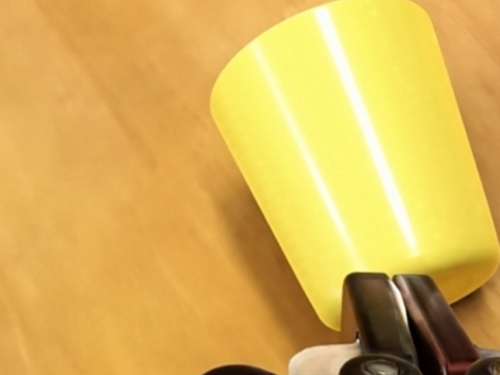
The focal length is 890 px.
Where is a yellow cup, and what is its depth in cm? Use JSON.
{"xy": [326, 85], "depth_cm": 25.5}
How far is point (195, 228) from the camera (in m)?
0.340
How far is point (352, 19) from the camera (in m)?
0.260
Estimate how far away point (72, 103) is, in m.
0.391
